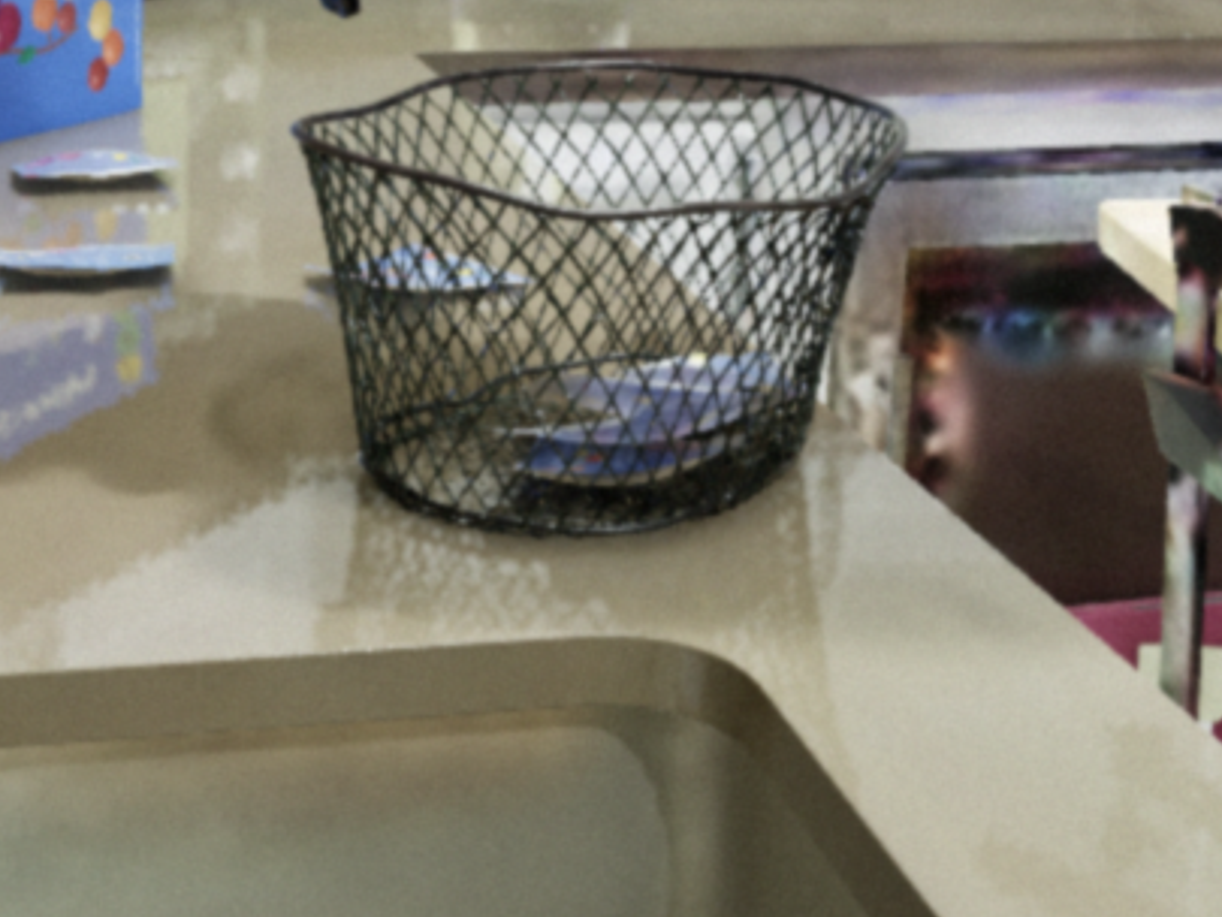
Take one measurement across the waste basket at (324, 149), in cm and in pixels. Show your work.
Physical size ≈ 14.7 cm
Edges: (341, 317), (850, 278)
Apparent size = sqrt((850 - 341)^2 + (317 - 278)^2) = 510 px
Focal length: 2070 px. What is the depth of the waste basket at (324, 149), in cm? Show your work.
Distance from the camera = focal length * physical size / apparent size = 2070 * 14.7 / 510 = 59.7 cm
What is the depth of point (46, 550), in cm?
57.6
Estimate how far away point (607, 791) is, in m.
0.542
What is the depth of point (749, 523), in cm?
59.9
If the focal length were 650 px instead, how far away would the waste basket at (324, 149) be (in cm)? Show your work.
Distance from the camera = focal length * physical size / apparent size = 650 * 14.7 / 510 = 18.7 cm
